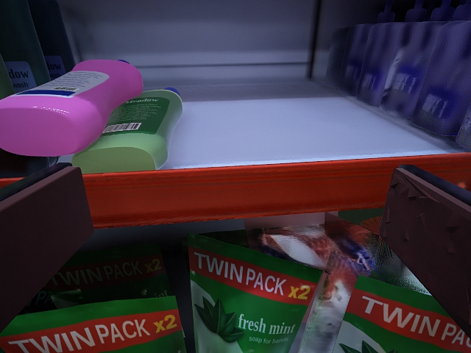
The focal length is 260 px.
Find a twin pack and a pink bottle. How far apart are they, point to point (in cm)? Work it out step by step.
Twin pack: pixel (234, 304), depth ≈ 33.2 cm
Pink bottle: pixel (34, 120), depth ≈ 19.2 cm
Gap in the image plane ≈ 24.8 cm
Depth gap = 33.2 − 19.2 = 14.0 cm
Total distance = √(gap in the image plane² + depth gap²) = √(24.8² + 14.0²) = 28.5 cm
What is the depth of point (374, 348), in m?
0.273
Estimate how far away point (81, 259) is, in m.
0.310
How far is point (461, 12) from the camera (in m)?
0.330
